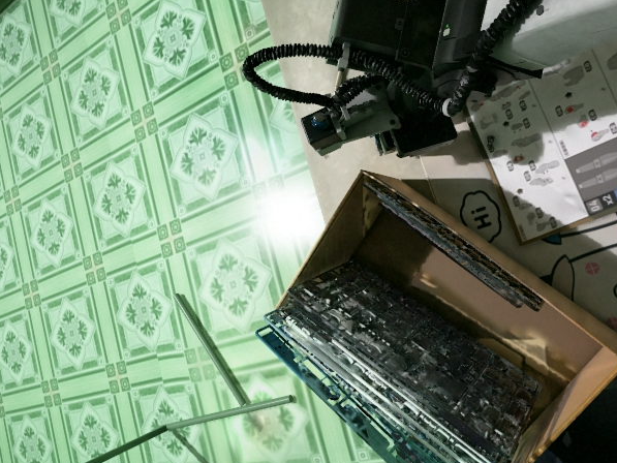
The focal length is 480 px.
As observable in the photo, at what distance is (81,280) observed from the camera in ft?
4.43

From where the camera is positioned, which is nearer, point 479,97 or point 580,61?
point 479,97

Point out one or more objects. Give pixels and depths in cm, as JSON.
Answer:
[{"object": "gray plastic runners", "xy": [522, 395], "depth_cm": 49.0}, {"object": "parts runner", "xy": [356, 419], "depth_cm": 46.3}]

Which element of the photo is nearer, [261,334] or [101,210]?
[261,334]

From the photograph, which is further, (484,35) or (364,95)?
(364,95)

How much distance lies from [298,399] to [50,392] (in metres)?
0.86

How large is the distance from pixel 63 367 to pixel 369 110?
130.6 cm

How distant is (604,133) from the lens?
0.50 meters

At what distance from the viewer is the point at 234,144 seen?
108.7 cm

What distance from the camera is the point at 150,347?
1.22m

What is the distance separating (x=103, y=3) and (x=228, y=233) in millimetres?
730

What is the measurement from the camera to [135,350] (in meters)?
1.25

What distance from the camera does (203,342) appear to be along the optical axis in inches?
43.62

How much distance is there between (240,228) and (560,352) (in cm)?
72.0

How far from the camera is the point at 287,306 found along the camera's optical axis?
1.844ft

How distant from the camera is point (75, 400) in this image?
4.480 feet

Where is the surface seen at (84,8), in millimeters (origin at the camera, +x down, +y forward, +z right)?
(-603, 1333, -608)

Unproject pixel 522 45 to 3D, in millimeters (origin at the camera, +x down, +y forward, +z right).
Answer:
(-108, 284, 125)
